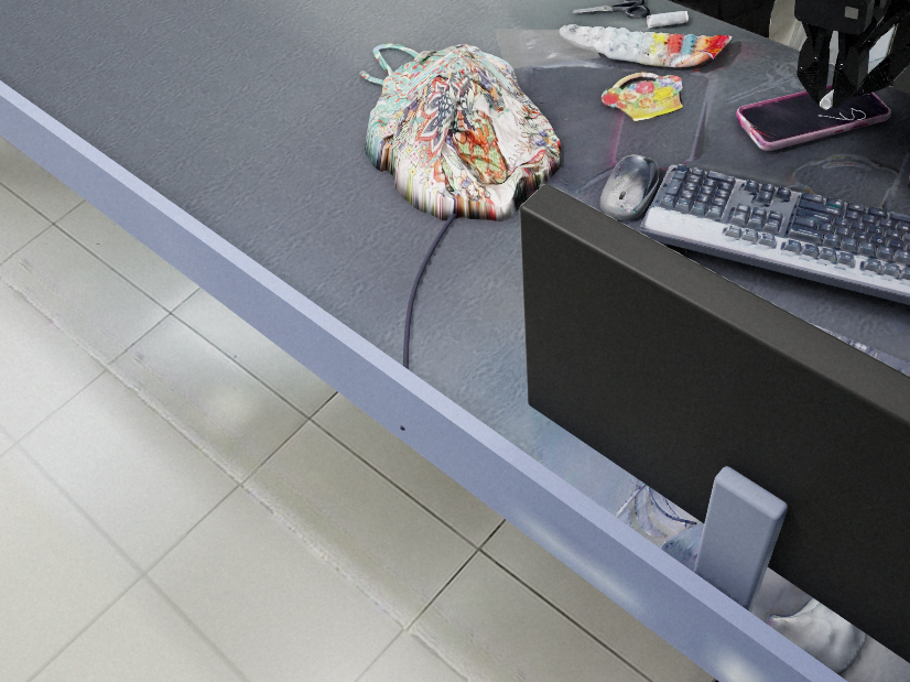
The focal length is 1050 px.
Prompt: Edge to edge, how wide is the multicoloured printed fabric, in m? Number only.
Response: 0.26

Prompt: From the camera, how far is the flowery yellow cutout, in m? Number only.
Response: 1.47

